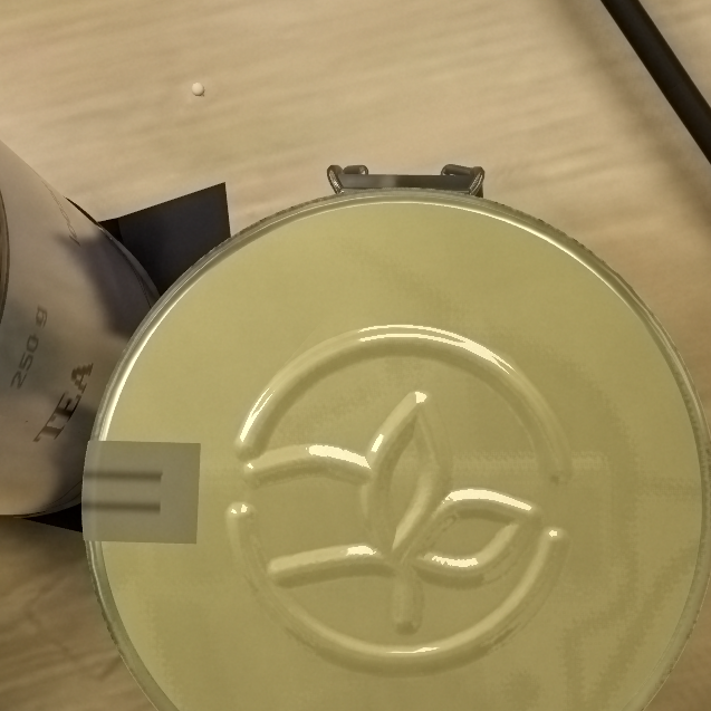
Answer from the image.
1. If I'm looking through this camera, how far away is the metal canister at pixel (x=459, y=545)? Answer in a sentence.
Looking through the camera, the metal canister at pixel (x=459, y=545) is about 0.168 meters away.
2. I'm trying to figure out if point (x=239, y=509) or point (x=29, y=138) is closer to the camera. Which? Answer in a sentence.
Between point (x=239, y=509) and point (x=29, y=138), the lens is nearest to point (x=239, y=509).
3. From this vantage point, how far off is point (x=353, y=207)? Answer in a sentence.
Judging by eye, point (x=353, y=207) is 0.175 meters from the camera.
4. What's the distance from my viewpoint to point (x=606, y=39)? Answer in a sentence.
Seen from the camera, point (x=606, y=39) lies at a depth of 0.352 meters.
